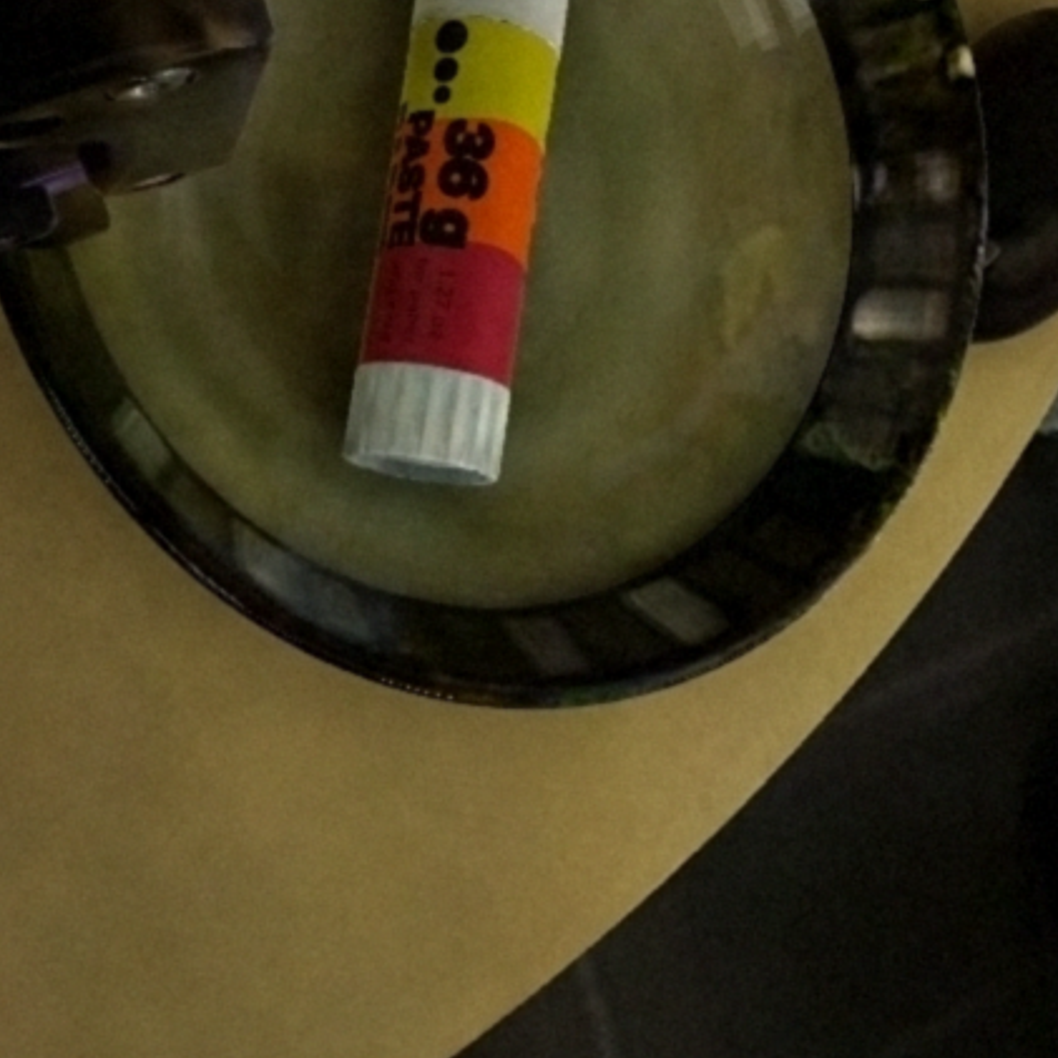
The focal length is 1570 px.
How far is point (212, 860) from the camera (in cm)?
30.2
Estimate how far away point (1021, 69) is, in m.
0.372
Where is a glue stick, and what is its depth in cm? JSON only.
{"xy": [456, 81], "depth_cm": 28.8}
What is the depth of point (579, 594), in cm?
30.3
